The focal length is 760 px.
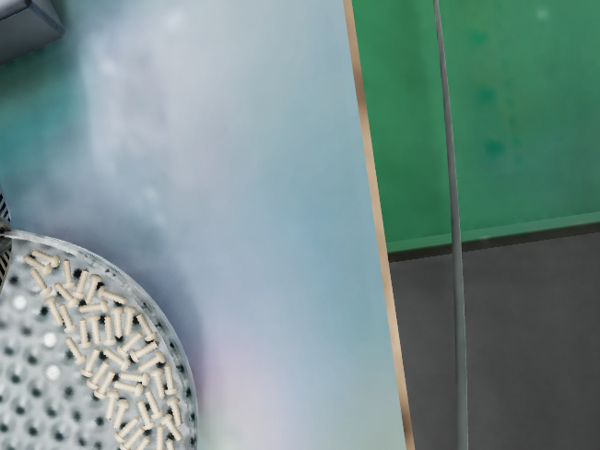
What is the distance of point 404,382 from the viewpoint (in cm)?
22.9

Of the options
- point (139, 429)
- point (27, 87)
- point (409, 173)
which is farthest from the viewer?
point (409, 173)

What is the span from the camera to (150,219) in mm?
226

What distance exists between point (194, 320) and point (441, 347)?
461mm

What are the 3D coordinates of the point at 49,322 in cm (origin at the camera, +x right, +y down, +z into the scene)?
(-6.8, 2.6, 20.5)

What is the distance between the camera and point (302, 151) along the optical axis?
0.226 m

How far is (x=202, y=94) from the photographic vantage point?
0.741ft

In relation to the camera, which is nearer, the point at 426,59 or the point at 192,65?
the point at 192,65

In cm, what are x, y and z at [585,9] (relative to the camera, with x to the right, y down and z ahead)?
(36.4, -27.4, 97.2)

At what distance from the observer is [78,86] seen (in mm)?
225

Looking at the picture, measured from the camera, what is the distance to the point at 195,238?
22.6cm

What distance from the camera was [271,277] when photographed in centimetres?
22.6

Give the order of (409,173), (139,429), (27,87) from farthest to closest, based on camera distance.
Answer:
1. (409,173)
2. (27,87)
3. (139,429)

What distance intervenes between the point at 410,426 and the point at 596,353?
0.484m

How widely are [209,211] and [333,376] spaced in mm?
61

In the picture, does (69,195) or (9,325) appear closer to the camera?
(9,325)

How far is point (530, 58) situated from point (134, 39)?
2.739ft

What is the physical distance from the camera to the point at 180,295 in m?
0.226

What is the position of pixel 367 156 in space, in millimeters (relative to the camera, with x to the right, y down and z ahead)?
(20, -21, 229)

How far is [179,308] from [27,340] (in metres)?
0.044

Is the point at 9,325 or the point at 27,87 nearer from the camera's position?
the point at 9,325

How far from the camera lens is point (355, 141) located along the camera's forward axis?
0.226 metres

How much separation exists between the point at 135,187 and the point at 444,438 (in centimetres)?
50.1
